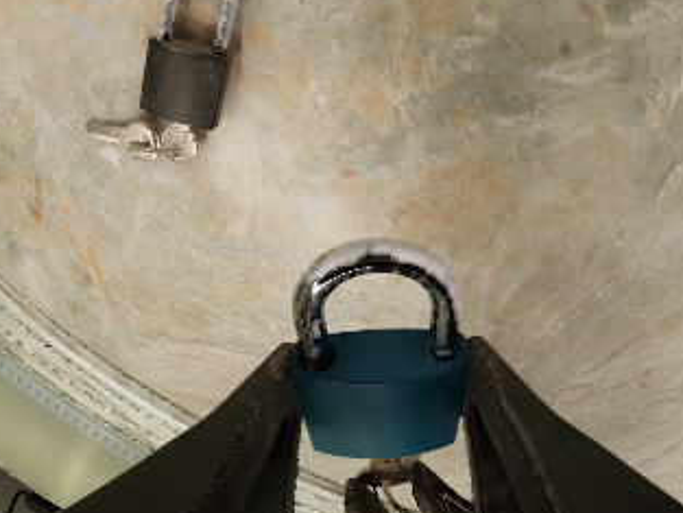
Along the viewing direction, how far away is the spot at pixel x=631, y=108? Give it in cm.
13.4
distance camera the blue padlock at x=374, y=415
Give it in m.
0.090
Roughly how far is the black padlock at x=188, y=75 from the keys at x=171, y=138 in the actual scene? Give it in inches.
1.2
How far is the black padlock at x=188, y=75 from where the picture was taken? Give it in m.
0.135
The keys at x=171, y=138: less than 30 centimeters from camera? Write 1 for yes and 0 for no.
1
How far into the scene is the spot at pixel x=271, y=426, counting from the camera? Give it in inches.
2.9
